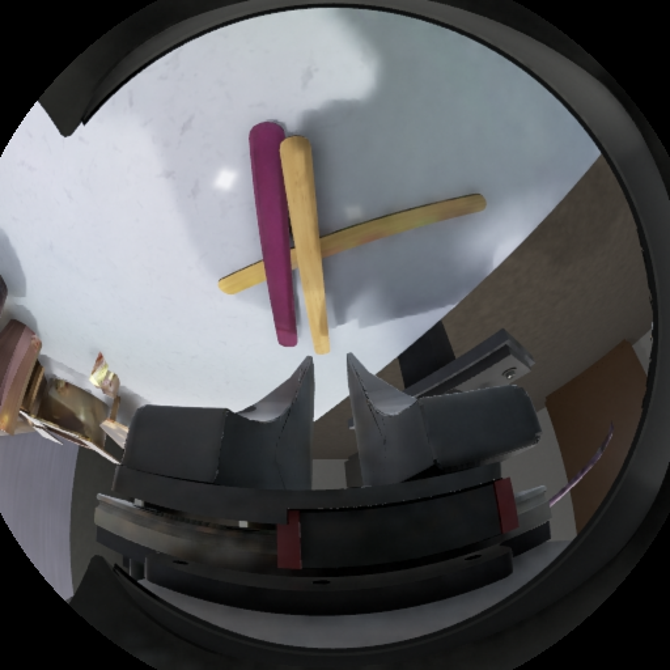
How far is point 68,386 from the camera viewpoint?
0.20m

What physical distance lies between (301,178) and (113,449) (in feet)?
3.06

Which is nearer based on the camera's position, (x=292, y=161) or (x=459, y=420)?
(x=459, y=420)

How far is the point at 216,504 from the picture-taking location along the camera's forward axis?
25 millimetres

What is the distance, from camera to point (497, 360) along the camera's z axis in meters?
0.19

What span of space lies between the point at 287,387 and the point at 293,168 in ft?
0.27

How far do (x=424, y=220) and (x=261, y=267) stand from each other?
0.257 feet

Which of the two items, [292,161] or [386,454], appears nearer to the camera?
[386,454]

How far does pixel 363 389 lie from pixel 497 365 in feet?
0.56

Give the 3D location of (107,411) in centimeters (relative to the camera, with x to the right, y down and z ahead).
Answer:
(-32.2, 10.9, 26.0)

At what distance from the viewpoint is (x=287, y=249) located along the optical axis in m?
0.11

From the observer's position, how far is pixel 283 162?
0.08 m

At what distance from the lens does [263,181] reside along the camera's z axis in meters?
0.08

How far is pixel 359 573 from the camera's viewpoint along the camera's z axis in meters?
0.02

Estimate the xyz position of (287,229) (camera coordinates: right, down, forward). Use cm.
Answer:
(-2.0, -4.4, 10.2)

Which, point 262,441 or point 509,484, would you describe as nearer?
point 509,484

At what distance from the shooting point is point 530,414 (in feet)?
0.10
